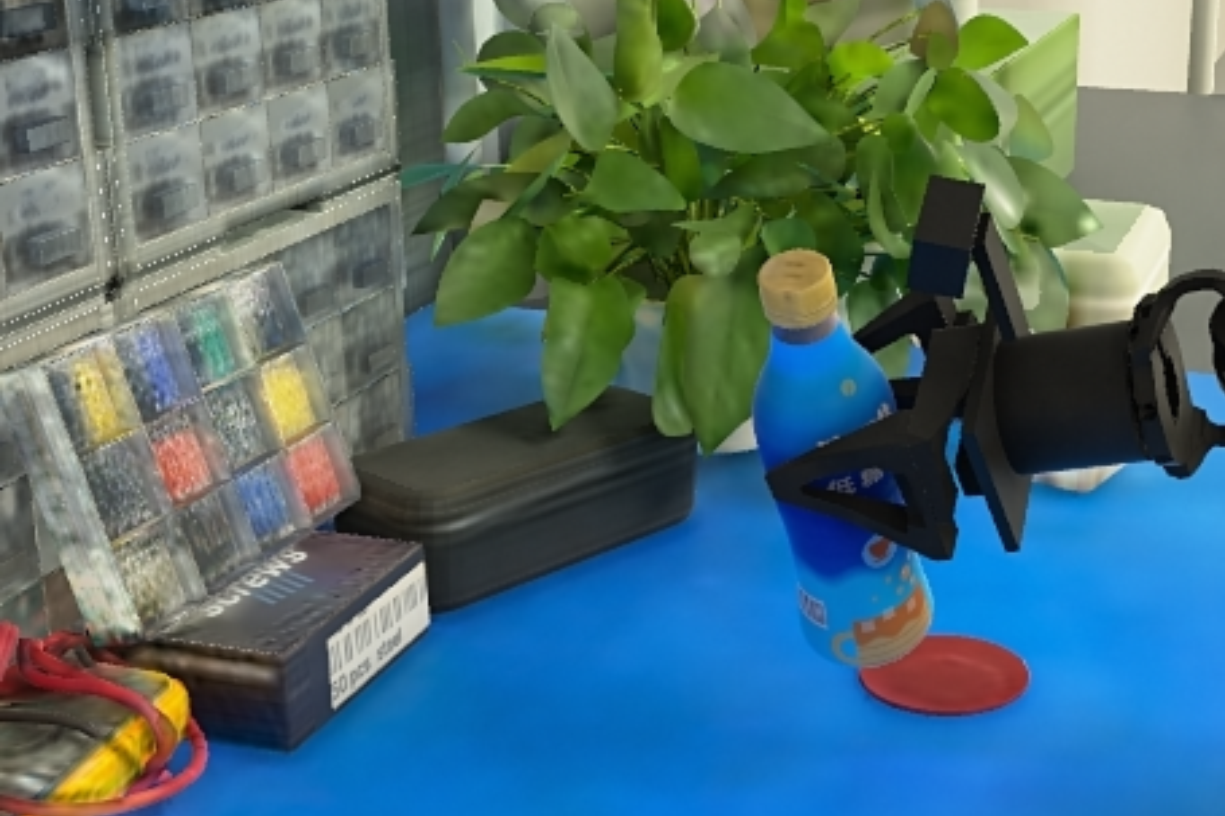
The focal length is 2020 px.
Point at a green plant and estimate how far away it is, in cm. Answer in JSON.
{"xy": [806, 144], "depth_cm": 116.9}
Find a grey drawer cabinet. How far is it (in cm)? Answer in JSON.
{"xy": [184, 68], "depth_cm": 101.9}
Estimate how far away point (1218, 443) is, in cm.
82.5
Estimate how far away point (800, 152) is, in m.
1.213
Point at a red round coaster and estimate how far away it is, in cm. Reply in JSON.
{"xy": [924, 685], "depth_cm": 101.0}
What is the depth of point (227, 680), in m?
0.938
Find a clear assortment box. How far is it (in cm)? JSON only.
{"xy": [200, 399], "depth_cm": 98.3}
